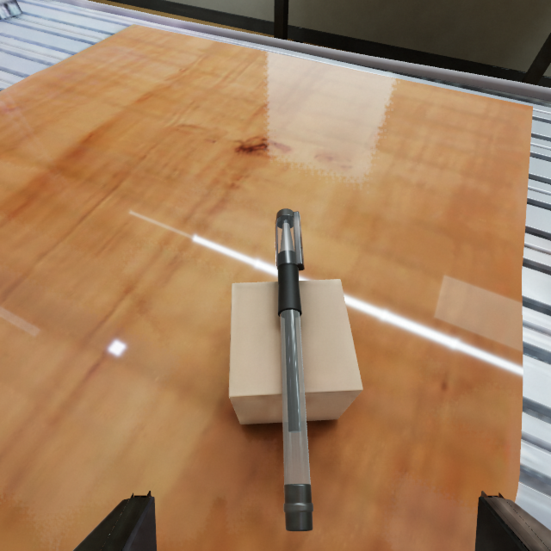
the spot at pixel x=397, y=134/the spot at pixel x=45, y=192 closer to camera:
the spot at pixel x=45, y=192
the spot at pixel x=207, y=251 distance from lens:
264 mm
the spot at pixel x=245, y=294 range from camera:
167 mm
